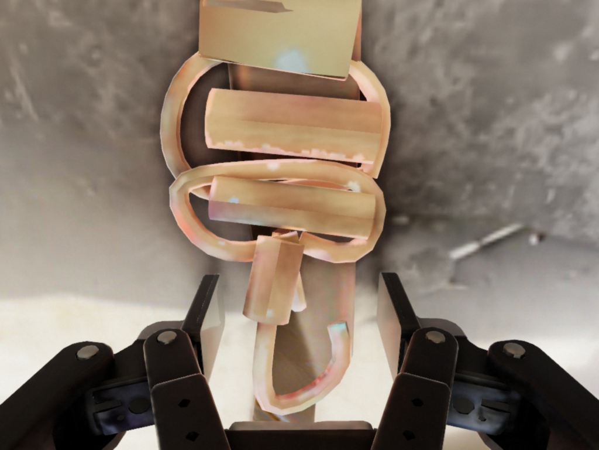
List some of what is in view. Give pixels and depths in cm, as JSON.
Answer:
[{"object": "brown strap", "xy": [317, 174], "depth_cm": 13.0}]

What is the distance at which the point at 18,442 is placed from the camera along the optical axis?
0.084 metres

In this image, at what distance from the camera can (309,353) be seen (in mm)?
172

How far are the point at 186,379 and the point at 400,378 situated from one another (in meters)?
0.046

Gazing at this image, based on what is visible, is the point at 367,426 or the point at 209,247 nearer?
the point at 367,426

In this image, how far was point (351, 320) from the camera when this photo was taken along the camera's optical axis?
168mm

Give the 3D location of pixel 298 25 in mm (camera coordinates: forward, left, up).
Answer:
(130, 0, 60)

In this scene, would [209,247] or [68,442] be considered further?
[209,247]

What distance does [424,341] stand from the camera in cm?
11.2

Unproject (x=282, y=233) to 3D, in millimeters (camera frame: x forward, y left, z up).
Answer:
(142, 6, -3)

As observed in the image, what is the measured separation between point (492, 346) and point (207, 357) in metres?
0.081

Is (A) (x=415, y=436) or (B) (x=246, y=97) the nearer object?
(A) (x=415, y=436)

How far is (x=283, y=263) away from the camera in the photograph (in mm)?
129

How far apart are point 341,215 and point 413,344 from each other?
0.135 feet

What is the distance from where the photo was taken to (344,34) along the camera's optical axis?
13.0 cm

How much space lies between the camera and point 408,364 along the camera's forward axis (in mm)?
103

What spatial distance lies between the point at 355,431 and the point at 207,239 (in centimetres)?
7.2

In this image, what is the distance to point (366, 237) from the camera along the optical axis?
132 mm
